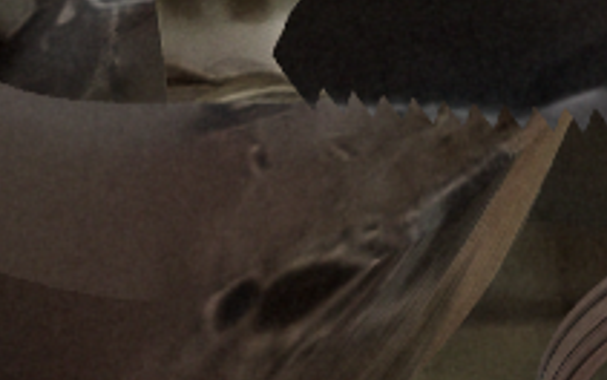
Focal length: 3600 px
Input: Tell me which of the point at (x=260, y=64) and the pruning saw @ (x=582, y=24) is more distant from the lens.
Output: the point at (x=260, y=64)
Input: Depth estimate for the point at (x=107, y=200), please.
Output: around 91.3 centimeters
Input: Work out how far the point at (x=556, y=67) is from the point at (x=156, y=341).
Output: around 17.8 centimeters
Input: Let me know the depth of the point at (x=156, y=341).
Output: around 90.4 centimeters
